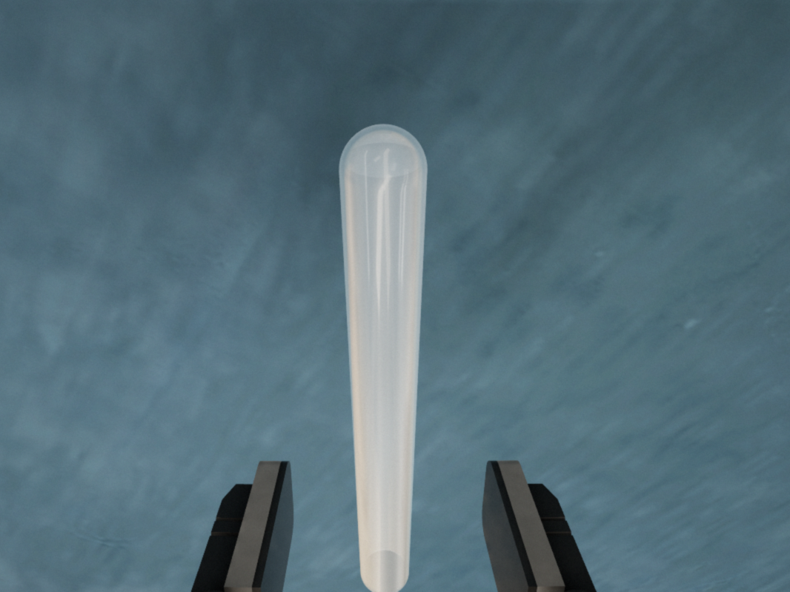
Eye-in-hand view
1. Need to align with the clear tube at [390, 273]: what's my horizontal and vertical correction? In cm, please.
right: 0 cm, up: 5 cm
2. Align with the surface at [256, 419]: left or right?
left
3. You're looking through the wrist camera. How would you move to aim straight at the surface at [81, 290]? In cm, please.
left: 9 cm, up: 3 cm
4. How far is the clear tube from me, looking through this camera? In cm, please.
15 cm
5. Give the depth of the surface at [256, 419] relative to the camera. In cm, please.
22 cm
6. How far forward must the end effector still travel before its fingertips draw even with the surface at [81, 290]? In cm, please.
5 cm
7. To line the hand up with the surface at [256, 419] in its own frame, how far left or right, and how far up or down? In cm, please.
left: 5 cm, down: 3 cm
